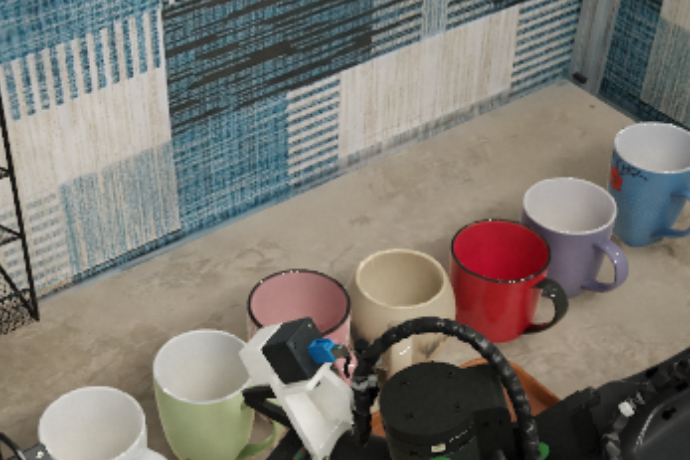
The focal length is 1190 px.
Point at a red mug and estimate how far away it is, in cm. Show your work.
Location: (480, 257)
Opposite edges: (483, 219), (520, 336)
Span in pixels = √((520 − 483)² + (336 − 219)²) = 123 px
Actual span ≈ 11.4 cm
Distance = focal length × actual span ÷ span in pixels = 1190 × 11.4 ÷ 123 = 110.3 cm
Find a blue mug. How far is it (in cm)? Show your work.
Location: (643, 214)
Opposite edges: (650, 121), (662, 239)
Span in pixels = √((662 − 650)² + (239 − 121)²) = 119 px
Actual span ≈ 11.8 cm
Distance = focal length × actual span ÷ span in pixels = 1190 × 11.8 ÷ 119 = 118.0 cm
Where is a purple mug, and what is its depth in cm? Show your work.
Location: (577, 226)
Opposite edges: (560, 177), (584, 294)
Span in pixels = √((584 − 560)² + (294 − 177)²) = 119 px
Actual span ≈ 11.5 cm
Distance = focal length × actual span ÷ span in pixels = 1190 × 11.5 ÷ 119 = 115.0 cm
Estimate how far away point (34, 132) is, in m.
1.112
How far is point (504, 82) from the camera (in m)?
1.430
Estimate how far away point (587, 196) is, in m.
1.151
